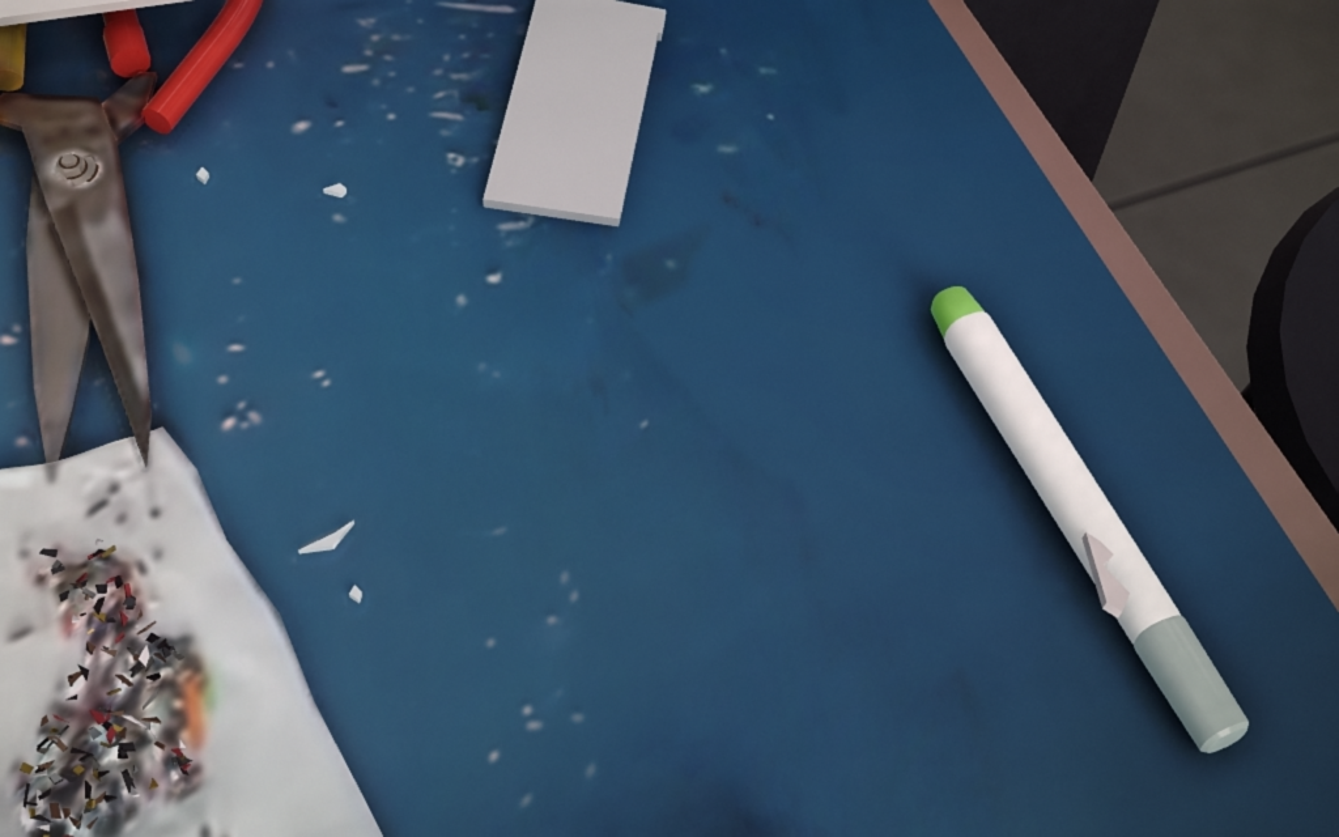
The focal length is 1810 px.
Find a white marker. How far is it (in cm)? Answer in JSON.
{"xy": [1135, 600], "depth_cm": 38.5}
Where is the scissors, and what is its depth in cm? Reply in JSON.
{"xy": [79, 279], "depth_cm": 42.3}
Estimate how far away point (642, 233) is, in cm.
44.9
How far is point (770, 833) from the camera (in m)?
0.363
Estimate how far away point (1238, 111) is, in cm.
152.0
